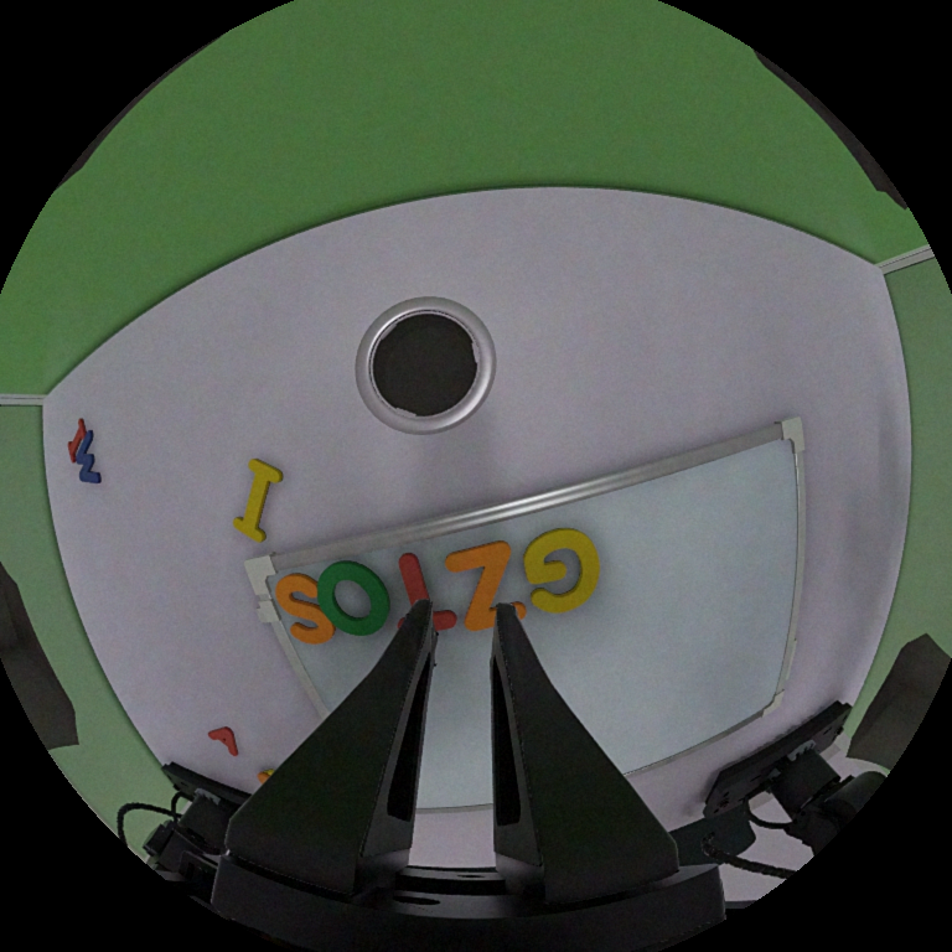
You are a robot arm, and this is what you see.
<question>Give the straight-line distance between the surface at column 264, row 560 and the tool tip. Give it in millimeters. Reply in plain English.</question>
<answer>Straight-line range from the fingertips to the surface at column 264, row 560: 133 millimeters.</answer>
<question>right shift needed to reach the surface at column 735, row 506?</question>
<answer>Yep.</answer>
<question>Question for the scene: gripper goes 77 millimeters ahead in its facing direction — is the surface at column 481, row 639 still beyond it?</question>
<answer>Nope.</answer>
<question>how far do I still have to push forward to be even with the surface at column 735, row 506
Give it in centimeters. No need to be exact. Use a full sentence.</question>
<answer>The along-axis distance from the fingertips to the surface at column 735, row 506 works out to 7 centimeters.</answer>
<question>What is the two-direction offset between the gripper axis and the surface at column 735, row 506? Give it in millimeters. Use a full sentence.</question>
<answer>The in-plane displacement from the gripper axis to the surface at column 735, row 506 amounts to 148 millimeters to the right and 14 millimeters down.</answer>
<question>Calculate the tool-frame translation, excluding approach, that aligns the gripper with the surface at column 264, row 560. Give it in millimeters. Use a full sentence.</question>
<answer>Aligning the claw with the surface at column 264, row 560 in the end effector's frame takes 114 millimeters to the left and 42 millimeters down.</answer>
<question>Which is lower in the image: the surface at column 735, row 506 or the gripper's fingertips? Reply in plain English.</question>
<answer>The gripper's fingertips are lower in the image.</answer>
